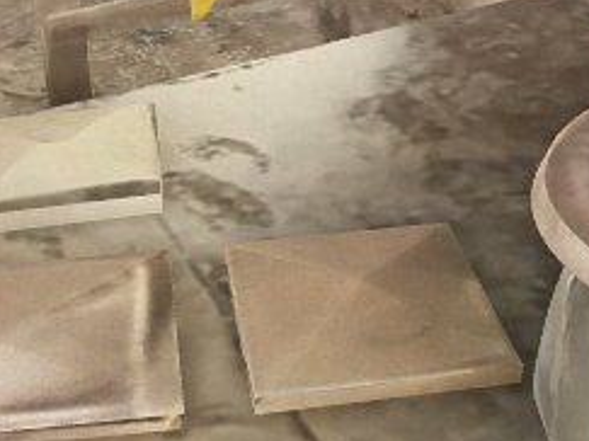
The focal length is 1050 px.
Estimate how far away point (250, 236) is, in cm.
33.5
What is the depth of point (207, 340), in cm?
29.7
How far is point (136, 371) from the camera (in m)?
0.276
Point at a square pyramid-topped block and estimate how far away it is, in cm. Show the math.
Position in the image: (376, 311)
Edges: (237, 329), (486, 299)
Span in pixels = √((486 − 237)² + (329 − 299)²) = 251 px
True span ≈ 7.0 cm
Depth = focal length × true span / span in pixels = 1050 × 7.0 / 251 = 29.3 cm
